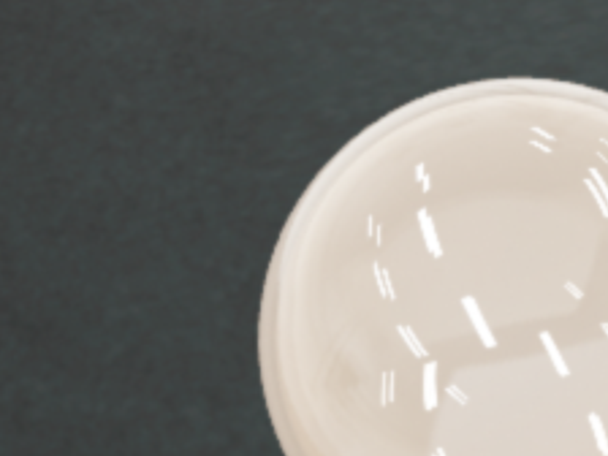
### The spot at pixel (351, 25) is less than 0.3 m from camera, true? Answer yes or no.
yes

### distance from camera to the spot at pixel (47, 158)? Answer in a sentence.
From where the picture was taken, the spot at pixel (47, 158) is about 0.232 m away.

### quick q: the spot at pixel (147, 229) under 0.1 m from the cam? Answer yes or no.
no

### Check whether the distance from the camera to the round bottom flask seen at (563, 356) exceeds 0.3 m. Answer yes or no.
no

